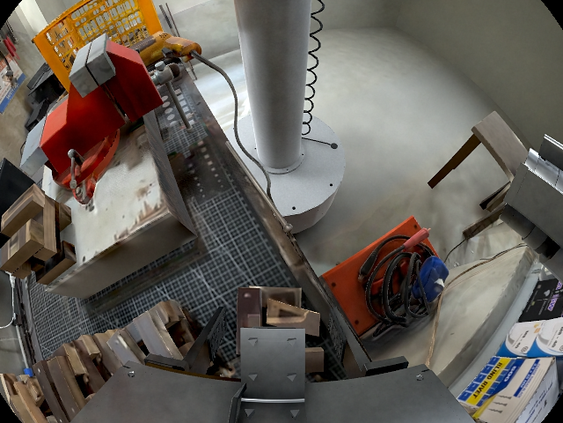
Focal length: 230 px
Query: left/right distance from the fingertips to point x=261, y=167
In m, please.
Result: 0.024 left
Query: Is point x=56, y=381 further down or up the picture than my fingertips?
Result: down
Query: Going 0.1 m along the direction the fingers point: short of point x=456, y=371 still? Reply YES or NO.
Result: NO
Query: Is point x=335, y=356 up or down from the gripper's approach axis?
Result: down
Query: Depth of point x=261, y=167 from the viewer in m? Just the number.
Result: 0.317
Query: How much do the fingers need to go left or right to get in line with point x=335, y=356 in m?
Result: 0.059 right
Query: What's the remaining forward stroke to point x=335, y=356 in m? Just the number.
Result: 0.006
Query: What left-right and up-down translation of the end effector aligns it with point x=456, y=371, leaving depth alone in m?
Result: 0.316 right and 0.191 down
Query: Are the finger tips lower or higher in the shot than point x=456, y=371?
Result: higher
